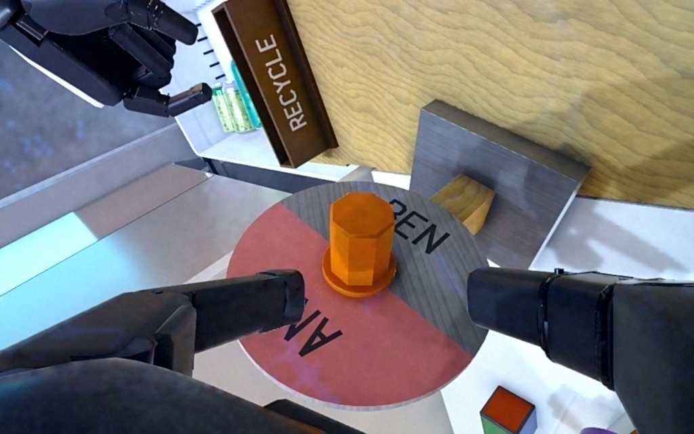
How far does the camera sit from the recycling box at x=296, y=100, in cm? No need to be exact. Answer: roughly 32 centimeters
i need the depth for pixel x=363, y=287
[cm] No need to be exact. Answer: roughly 16 centimeters
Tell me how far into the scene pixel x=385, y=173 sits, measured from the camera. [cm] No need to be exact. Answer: roughly 32 centimeters
